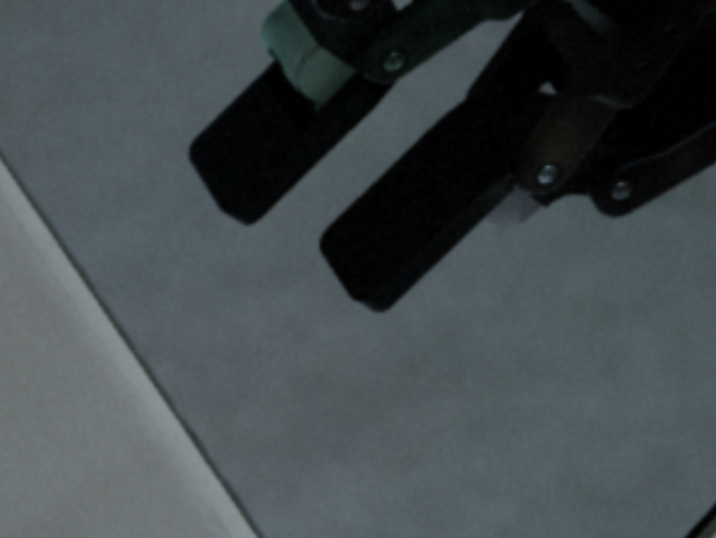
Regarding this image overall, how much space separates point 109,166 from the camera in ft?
4.00

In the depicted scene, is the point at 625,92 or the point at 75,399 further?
the point at 625,92

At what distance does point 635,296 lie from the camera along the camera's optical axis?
46.38 inches

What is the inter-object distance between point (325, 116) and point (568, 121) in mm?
52

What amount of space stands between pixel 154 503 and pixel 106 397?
0.02 meters

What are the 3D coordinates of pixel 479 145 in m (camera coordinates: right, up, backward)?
(0.024, 0.024, -0.954)

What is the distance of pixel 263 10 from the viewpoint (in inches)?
49.49

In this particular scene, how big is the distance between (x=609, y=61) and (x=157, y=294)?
273mm

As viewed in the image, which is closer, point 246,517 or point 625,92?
point 246,517

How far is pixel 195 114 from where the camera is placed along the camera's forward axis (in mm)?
1230

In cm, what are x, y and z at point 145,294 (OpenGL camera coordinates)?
(-5.2, -0.6, -118.5)

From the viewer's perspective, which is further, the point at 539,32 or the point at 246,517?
the point at 539,32

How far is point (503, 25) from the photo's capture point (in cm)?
125.0

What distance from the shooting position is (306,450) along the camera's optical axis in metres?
1.15

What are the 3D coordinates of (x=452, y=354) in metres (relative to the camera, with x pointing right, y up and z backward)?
(0.023, -0.020, -1.167)

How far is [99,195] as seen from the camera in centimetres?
121.0

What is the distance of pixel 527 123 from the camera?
3.122ft

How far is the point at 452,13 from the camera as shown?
91.1 cm

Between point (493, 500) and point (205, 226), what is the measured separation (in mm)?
117

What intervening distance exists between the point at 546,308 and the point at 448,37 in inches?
10.60

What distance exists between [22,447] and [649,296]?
470 mm
